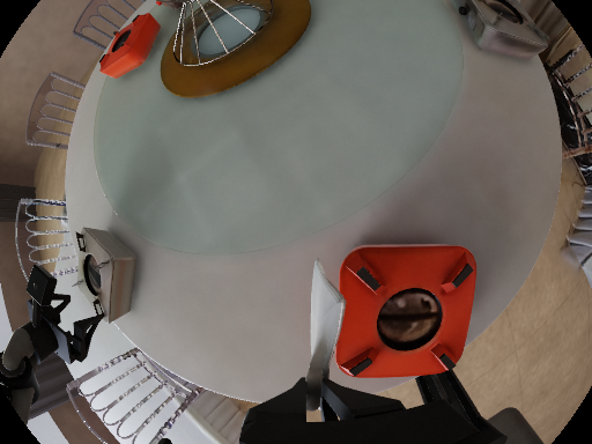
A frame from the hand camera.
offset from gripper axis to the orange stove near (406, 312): right: 0.12 metres / up: 0.01 metres
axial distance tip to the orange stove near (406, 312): 0.12 metres
